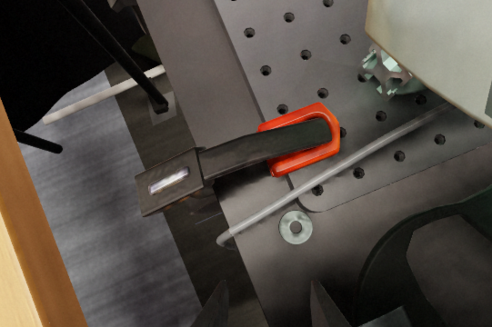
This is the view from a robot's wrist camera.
claw tip to the washer distance: 5.3 centimeters
the spot at (376, 253) ahead of fingertips along the approach axis: 3.9 centimeters
the spot at (376, 253) side relative to gripper (left/right): right
